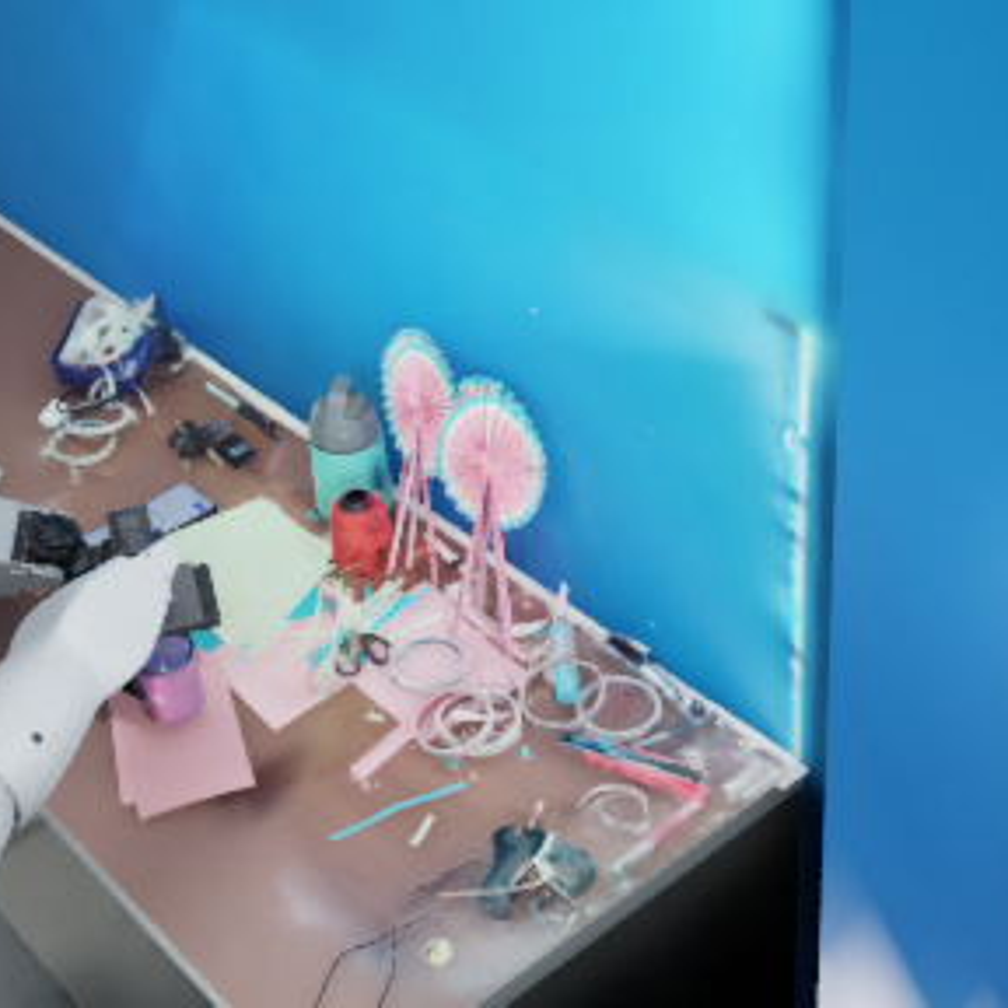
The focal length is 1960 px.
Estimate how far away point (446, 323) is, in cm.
215.7
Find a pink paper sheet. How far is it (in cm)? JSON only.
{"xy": [190, 757], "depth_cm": 211.1}
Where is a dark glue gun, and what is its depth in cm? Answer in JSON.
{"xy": [572, 880], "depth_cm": 188.9}
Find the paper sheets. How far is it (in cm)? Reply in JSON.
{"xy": [257, 684], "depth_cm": 219.4}
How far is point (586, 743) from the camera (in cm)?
203.6
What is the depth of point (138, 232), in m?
2.723
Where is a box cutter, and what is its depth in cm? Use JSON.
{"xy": [680, 775], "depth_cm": 197.6}
